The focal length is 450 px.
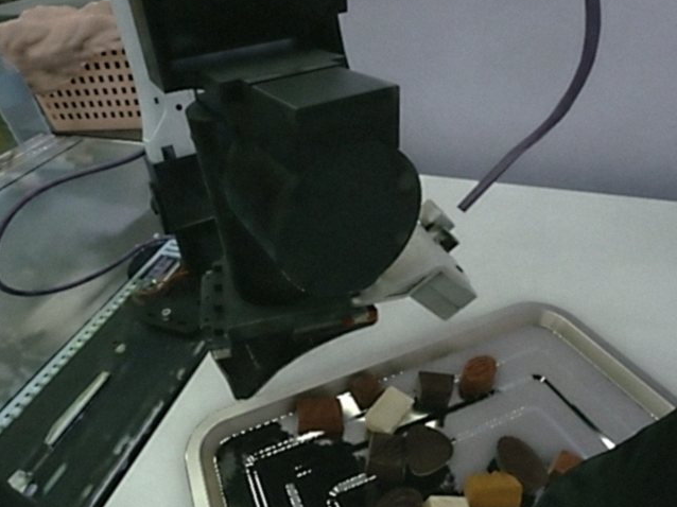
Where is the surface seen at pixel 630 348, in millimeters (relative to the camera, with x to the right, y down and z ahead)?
(242, 82, 406)

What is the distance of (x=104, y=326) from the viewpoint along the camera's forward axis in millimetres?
420

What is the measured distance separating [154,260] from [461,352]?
1.144ft

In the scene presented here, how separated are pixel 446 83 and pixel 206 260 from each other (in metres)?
0.393

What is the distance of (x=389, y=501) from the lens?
0.921 ft

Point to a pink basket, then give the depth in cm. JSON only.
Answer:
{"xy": [85, 122], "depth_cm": 81.2}

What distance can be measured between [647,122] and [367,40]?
0.347 meters

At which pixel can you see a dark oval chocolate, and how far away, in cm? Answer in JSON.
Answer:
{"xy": [531, 465], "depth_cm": 30.2}

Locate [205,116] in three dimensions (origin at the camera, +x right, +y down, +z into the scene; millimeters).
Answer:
(-60, -60, 193)

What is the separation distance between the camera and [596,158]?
616mm

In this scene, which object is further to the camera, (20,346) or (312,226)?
(20,346)

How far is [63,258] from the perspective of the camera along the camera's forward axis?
510mm

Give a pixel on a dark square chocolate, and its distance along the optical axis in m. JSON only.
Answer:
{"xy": [381, 460], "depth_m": 0.302}

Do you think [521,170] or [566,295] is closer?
[566,295]

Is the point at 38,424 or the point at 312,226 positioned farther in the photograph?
the point at 38,424

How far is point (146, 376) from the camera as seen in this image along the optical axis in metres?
0.373

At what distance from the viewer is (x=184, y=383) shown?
376 mm

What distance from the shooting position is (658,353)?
1.319ft

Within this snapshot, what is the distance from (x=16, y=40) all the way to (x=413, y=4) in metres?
0.633

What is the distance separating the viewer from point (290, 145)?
132 mm
